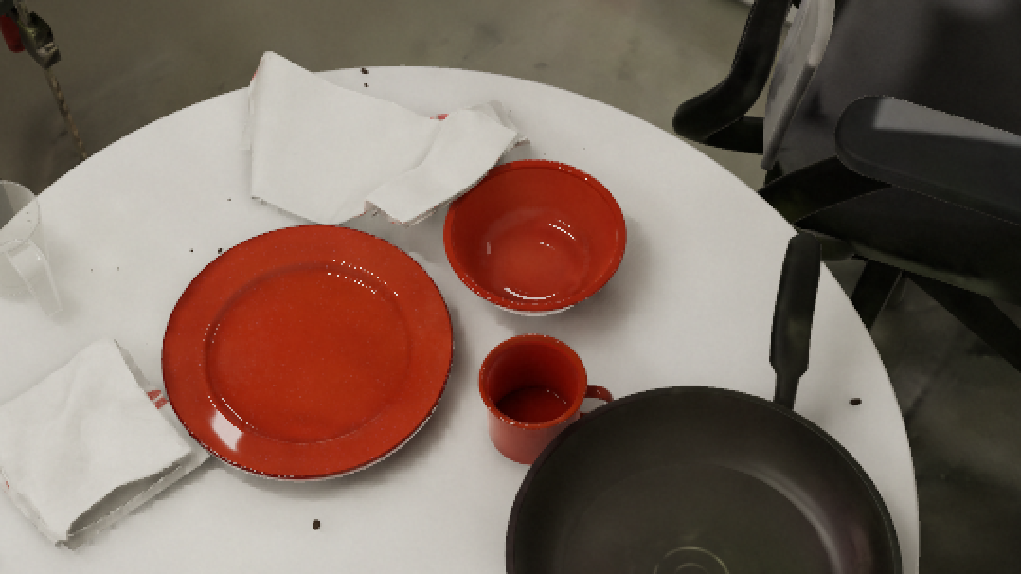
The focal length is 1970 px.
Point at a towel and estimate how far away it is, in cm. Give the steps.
Location: (50, 465)
Edge pixels: (9, 497), (160, 394)
Size in pixels = √((160 − 9)² + (497 − 394)²) = 183 px
Actual size ≈ 16.0 cm
Depth = focal length × actual size / size in pixels = 1970 × 16.0 / 183 = 172.2 cm
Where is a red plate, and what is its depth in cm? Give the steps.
Location: (283, 379)
Edge pixels: (161, 353), (452, 353)
Size in pixels = 452 − 161 = 291 px
Actual size ≈ 26.2 cm
Depth = focal length × actual size / size in pixels = 1970 × 26.2 / 291 = 177.4 cm
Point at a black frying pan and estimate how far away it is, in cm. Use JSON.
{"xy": [698, 516], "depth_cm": 167.8}
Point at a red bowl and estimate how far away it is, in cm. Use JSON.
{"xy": [535, 228], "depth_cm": 185.7}
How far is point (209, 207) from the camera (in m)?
1.904
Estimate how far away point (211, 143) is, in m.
1.949
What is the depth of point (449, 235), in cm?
179.1
